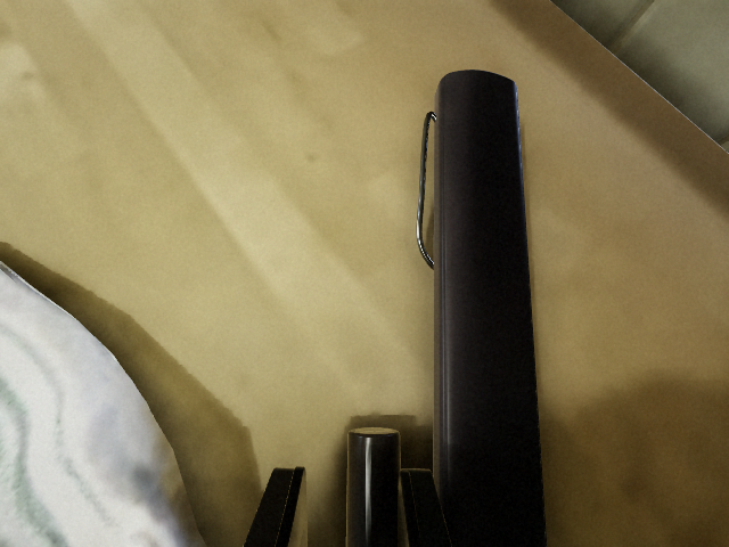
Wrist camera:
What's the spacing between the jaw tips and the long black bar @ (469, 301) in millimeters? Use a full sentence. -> The gap from the gripper tips to the long black bar @ (469, 301) is around 57 mm.
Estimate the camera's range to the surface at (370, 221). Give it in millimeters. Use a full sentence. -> From the lens, the surface at (370, 221) is about 120 mm away.
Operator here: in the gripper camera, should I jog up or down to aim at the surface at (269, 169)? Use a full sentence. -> From the wrist cam's viewpoint, getting the tool on the surface at (269, 169) means going up.
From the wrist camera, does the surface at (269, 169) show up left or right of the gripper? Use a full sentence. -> To bring the tool in line with the surface at (269, 169), nudge it left.
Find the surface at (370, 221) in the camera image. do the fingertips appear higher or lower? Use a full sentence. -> In the camera image, the fingertips appear lower than the surface at (370, 221).
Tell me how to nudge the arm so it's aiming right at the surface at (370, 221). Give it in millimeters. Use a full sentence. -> For the TCP to aim directly at the surface at (370, 221), the required in-plane correction is 5 mm right and 65 mm up.
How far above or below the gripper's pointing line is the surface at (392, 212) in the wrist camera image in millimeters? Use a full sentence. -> In the gripper's frame, the surface at (392, 212) sits relative to its pointing line, up or down, at 68 mm up.
